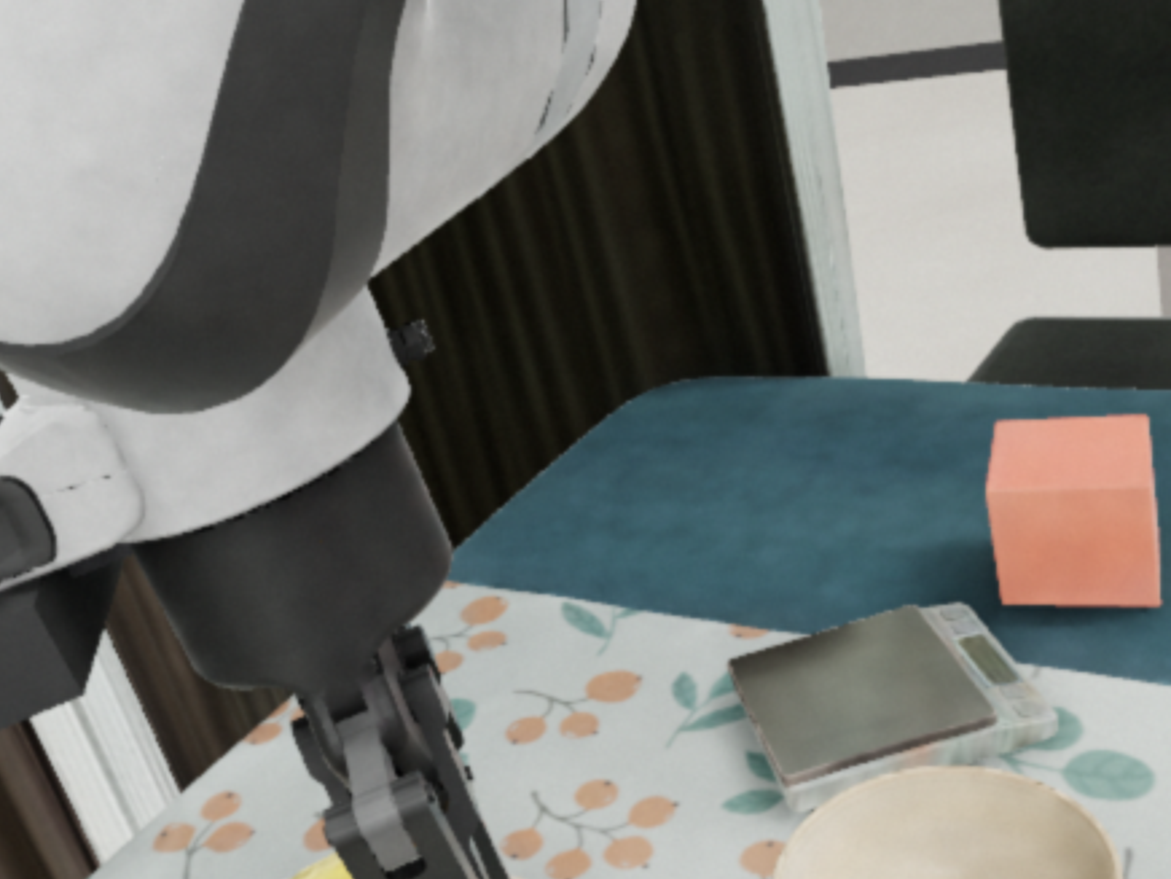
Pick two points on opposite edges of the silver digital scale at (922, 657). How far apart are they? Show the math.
Physical span ≈ 12.6 cm
Opposite edges: (757, 738), (1015, 661)
Apparent span = √((1015 - 757)² + (738 - 661)²) = 269 px
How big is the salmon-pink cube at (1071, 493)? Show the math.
Physical span ≈ 9.4 cm
Opposite edges: (1068, 419), (1076, 604)
Apparent span = √((1076 - 1068)² + (604 - 419)²) = 185 px
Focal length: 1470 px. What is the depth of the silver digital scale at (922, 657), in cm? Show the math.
Depth = focal length · physical span / apparent span = 1470 · 12.6 / 269 = 68.9 cm
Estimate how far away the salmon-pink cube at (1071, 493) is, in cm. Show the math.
Depth = focal length · physical span / apparent span = 1470 · 9.4 / 185 = 74.7 cm
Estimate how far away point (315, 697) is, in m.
0.362
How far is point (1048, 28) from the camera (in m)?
1.488
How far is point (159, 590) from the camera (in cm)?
36.5
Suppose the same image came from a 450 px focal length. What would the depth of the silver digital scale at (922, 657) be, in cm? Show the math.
Depth = focal length · physical span / apparent span = 450 · 12.6 / 269 = 21.1 cm
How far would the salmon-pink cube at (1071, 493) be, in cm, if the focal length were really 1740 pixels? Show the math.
Depth = focal length · physical span / apparent span = 1740 · 9.4 / 185 = 88.4 cm
